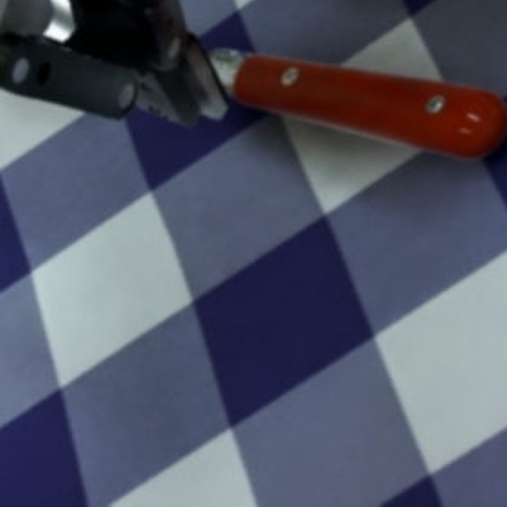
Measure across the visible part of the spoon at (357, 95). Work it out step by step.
Real size ~ 1.6 cm
Opposite edges: (350, 132), (362, 70)
Size in the image = sqrt((362 - 350)**2 + (132 - 70)**2) = 63 px
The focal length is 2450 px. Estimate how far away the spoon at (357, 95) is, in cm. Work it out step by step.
Distance = focal length * real size / size in the image = 2450 * 1.6 / 63 = 62.2 cm
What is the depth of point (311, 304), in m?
0.58
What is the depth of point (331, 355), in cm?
56.5
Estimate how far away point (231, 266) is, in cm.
60.1
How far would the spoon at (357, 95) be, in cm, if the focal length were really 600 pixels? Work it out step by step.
Distance = focal length * real size / size in the image = 600 * 1.6 / 63 = 15.2 cm
